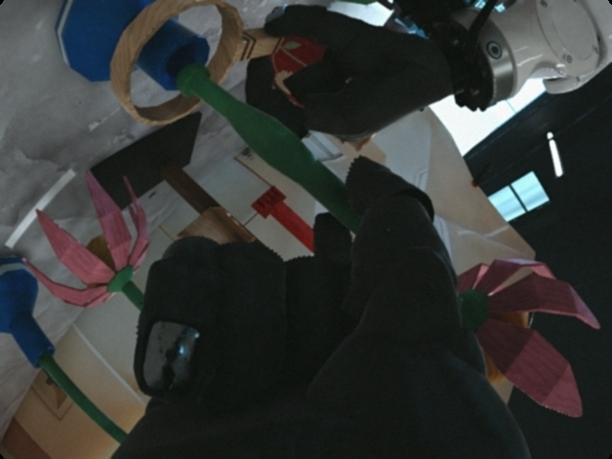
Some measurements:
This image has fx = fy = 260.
Q1. In this picture, how far from the camera is the flower at (x=524, y=360)? [cm] Format: JSON
A1. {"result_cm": 7.2}

Q2. How far away from the viewer does point (x=407, y=56) sit? [cm] Format: JSON
A2. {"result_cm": 12.9}

Q3. What is the distance between the camera and point (x=300, y=161)? [cm] Format: JSON
A3. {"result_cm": 10.3}

Q4. At what distance from the camera does point (x=31, y=165) appear? [cm] Format: JSON
A4. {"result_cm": 11.9}

Q5. How much further from the camera does point (x=70, y=195) appear to be than point (x=390, y=447)? [cm] Format: JSON
A5. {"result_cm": 16.4}

Q6. Where along the depth axis is point (x=350, y=191), counting from the camera? [cm] Format: JSON
A6. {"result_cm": 9.1}

